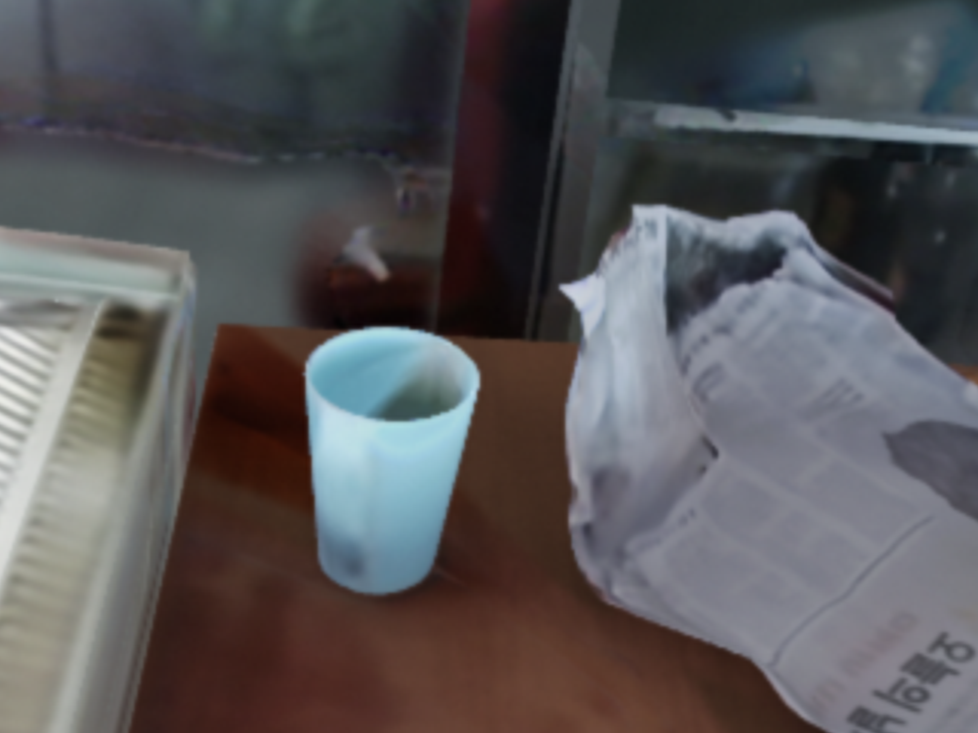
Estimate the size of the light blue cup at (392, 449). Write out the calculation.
Physical size ≈ 12.7 cm
Endpoints: (392, 327), (392, 591)
Size in the image = 591 - 327 = 264 px
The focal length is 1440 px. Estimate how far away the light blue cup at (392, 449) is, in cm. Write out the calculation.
Depth = focal length · physical size / size in the image = 1440 · 12.7 / 264 = 69.3 cm
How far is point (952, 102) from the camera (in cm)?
158.5
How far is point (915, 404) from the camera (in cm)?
88.9
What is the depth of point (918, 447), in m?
0.870
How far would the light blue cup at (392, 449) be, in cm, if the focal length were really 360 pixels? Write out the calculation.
Depth = focal length · physical size / size in the image = 360 · 12.7 / 264 = 17.3 cm
